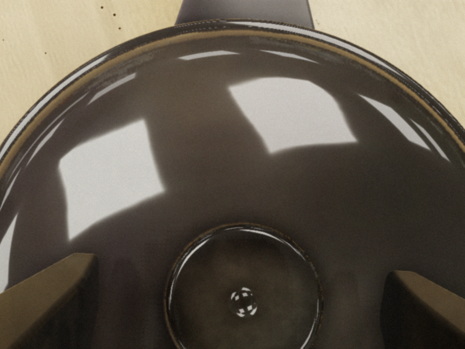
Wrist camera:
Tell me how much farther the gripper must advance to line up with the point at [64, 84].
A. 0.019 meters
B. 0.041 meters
B.

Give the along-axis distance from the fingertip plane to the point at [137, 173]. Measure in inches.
0.9 inches

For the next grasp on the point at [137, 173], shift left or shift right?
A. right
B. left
B.

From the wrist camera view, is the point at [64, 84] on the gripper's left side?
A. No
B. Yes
B.

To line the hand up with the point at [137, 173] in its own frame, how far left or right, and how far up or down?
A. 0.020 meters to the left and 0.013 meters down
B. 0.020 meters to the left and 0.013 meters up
B.

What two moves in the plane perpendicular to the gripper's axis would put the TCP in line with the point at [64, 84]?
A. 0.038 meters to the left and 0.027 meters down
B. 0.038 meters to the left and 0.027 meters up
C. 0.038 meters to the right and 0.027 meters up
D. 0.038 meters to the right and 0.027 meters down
B.

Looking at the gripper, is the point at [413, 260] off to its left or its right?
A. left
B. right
B.

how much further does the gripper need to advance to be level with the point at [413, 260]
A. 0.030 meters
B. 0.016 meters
B.

